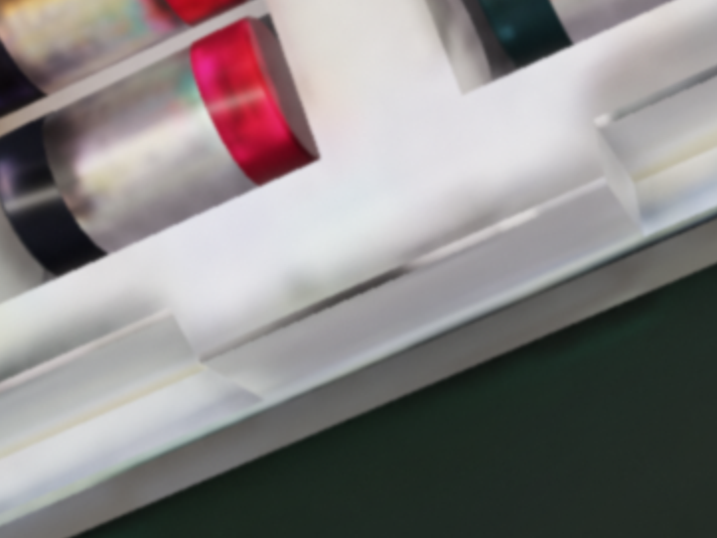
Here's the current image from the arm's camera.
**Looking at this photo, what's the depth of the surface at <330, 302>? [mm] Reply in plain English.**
The estimated depth of the surface at <330, 302> from the camera is 192 millimeters.

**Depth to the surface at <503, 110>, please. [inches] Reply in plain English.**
The estimated depth of the surface at <503, 110> from the camera is 7.5 inches.

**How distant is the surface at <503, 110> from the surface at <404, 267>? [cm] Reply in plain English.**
The actual distance between the surface at <404, 267> and the surface at <503, 110> is close to 1.9 centimeters.

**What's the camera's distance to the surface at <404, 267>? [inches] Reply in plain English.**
Looking through the camera, the surface at <404, 267> is about 7.5 inches away.

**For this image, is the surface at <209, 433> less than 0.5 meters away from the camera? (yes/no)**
Yes

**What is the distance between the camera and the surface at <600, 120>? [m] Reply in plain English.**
The surface at <600, 120> sits 0.186 meters from the camera.

